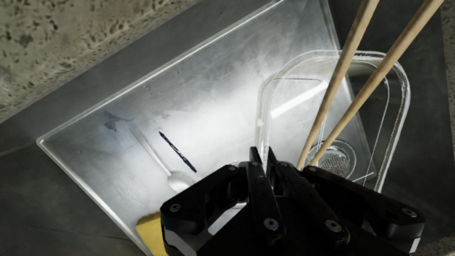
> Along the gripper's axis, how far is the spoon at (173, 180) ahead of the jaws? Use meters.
roughly 0.135 m
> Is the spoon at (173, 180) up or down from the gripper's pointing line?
down
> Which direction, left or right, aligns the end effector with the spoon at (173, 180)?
left
